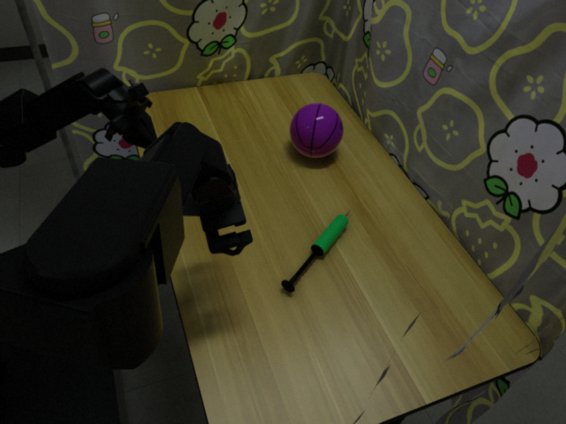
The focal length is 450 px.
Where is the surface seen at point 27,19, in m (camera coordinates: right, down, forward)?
(-0.627, -0.473, 1.107)

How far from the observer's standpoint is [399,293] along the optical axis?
2.907ft

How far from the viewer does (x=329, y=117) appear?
41.63 inches

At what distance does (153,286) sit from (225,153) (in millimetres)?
793

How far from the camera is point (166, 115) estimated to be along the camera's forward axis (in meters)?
1.211

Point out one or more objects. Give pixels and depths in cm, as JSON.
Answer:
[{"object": "purple mini basketball", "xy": [311, 138], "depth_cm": 105.6}, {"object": "green hand pump", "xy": [328, 236], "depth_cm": 93.0}]

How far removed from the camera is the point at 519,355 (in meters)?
0.818

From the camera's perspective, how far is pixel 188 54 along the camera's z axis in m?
1.247

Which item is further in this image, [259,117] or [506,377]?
[259,117]

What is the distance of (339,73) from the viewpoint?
1.377 meters

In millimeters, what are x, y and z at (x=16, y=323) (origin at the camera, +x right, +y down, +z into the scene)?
(-200, 84, 338)

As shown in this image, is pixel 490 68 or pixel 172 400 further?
pixel 172 400

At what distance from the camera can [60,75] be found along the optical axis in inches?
46.81

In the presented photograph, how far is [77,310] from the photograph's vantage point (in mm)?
310

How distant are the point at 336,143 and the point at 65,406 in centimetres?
95.4

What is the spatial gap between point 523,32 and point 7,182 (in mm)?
2045

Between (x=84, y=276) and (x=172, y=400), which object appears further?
(x=172, y=400)

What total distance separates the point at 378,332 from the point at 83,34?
978 millimetres
